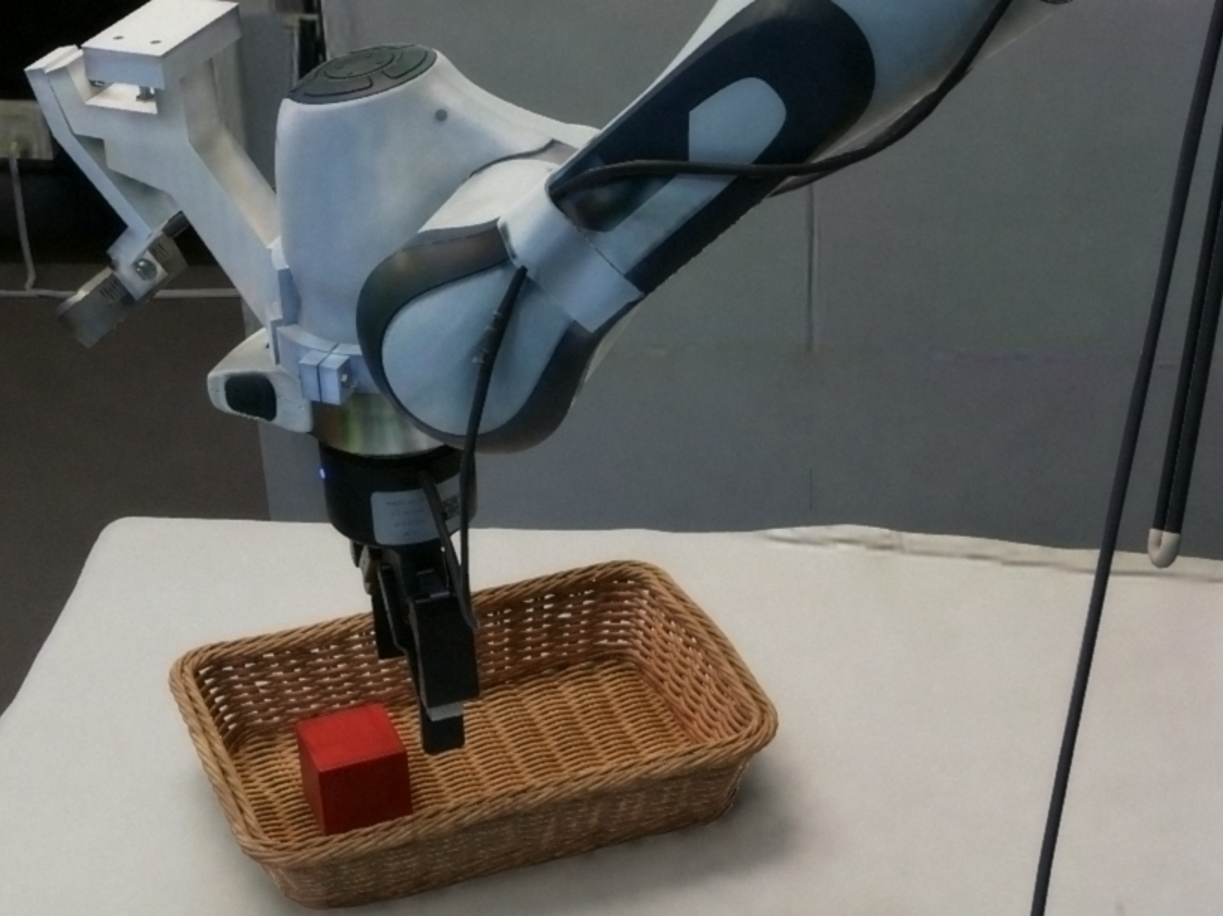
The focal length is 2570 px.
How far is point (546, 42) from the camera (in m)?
2.103
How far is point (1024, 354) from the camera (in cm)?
218.7
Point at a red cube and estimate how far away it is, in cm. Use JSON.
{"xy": [359, 743], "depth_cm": 137.4}
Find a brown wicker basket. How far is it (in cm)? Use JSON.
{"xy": [540, 759], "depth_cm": 143.7}
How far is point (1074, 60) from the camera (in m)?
2.043
